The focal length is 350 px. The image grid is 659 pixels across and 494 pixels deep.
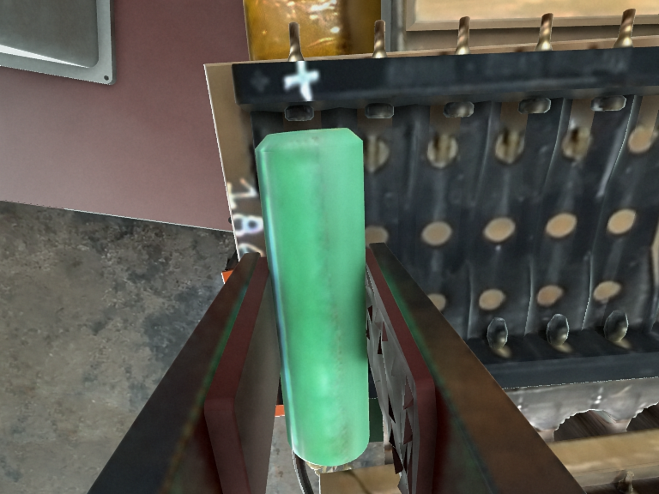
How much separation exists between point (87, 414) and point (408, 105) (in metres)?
1.360

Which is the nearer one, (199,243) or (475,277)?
(475,277)

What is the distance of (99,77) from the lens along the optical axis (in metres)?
0.499

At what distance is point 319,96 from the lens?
0.083 metres

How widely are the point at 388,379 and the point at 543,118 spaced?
92 mm

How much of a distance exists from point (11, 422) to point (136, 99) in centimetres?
115.6

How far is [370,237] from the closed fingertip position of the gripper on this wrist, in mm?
39

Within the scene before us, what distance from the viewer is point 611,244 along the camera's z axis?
0.118 metres

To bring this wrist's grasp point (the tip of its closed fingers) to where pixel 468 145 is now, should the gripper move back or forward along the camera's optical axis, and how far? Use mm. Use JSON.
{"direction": "forward", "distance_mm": 24}

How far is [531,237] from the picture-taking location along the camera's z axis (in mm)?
114

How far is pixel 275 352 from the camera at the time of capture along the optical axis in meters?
0.066

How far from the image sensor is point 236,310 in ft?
0.172

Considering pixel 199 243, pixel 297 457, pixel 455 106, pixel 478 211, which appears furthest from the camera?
pixel 199 243

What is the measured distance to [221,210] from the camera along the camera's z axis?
58.4 cm

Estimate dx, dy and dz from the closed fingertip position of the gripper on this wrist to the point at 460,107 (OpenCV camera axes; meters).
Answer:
(0.036, -0.046, 0.009)

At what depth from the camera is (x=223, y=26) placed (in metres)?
0.497

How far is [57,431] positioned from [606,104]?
4.891ft

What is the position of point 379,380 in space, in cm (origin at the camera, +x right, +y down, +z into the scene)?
(0.9, 2.3, 6.1)

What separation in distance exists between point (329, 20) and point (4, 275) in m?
1.070

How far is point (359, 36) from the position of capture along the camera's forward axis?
33.1 centimetres

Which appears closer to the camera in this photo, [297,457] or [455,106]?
[455,106]

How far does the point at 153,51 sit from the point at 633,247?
1.951 ft

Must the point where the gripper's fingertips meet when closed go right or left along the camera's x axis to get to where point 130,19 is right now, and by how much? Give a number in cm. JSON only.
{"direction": "left", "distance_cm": 27.5}

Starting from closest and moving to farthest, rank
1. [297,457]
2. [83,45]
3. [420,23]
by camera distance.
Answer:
[420,23]
[297,457]
[83,45]

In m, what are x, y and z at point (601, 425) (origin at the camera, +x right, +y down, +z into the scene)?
(0.138, 0.091, 0.178)

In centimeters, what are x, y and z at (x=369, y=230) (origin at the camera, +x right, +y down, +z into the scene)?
(1.3, -0.5, 11.1)

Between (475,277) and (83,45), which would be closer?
(475,277)
